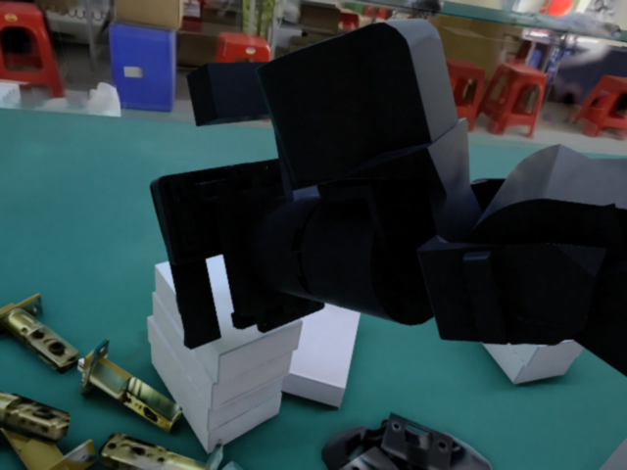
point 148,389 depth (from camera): 39.0cm.
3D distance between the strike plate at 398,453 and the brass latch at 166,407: 19.6cm.
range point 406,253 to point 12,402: 33.0cm.
